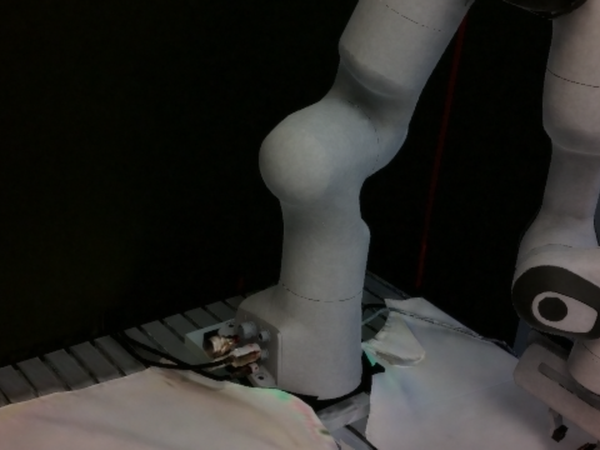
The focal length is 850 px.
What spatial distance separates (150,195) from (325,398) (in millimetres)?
398

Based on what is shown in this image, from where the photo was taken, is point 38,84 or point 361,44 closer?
point 361,44

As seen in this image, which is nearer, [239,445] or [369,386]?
[239,445]

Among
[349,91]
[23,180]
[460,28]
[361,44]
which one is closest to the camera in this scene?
[361,44]

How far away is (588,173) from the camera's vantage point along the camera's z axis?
3.315ft

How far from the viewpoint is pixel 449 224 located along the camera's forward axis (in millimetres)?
1775

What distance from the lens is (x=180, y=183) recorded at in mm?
1289

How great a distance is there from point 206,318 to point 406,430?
384 mm

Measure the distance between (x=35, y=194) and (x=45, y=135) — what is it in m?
0.083

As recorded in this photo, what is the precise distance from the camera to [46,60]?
107.6 centimetres

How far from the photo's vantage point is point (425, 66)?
938 mm

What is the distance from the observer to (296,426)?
108.1 cm

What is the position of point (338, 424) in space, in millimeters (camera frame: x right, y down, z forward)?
(51, 265, 1136)

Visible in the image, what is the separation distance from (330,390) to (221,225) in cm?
37.1

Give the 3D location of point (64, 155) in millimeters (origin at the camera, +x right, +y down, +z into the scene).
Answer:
(-319, -94, 1145)

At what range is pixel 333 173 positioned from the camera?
943mm

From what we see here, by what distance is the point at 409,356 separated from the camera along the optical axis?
126.8cm

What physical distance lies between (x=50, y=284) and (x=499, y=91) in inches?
38.07

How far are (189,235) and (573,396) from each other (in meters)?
0.613

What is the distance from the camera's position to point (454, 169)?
5.618ft

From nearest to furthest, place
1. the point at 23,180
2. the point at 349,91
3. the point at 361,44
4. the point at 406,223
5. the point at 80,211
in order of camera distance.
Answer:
the point at 361,44, the point at 349,91, the point at 23,180, the point at 80,211, the point at 406,223

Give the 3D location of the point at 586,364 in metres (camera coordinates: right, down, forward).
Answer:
(0.334, 0.162, 1.007)

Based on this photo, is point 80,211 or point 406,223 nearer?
point 80,211
